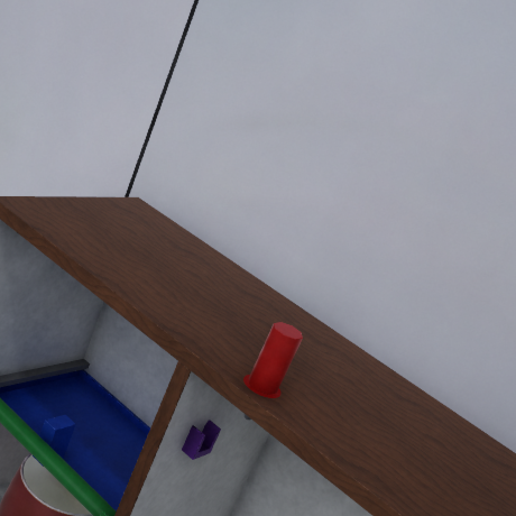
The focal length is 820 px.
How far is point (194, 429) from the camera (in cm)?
49.2
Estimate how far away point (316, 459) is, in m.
0.410
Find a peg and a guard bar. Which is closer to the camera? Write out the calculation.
Peg: pixel (277, 359), depth ≈ 43.2 cm
Guard bar: pixel (100, 505), depth ≈ 52.3 cm
Compare the depths: 43.2 < 52.3
Answer: peg
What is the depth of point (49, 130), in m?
0.730
